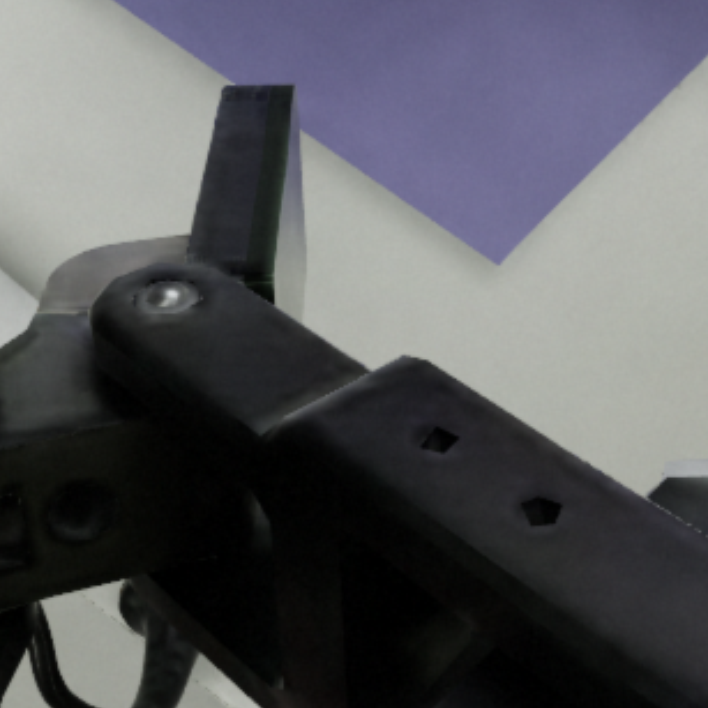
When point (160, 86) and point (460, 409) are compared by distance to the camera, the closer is point (460, 409).
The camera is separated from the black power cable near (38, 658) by sixteen inches.
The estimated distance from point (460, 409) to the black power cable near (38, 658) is thirteen inches.
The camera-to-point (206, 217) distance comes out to five inches.
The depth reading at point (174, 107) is seventeen inches.
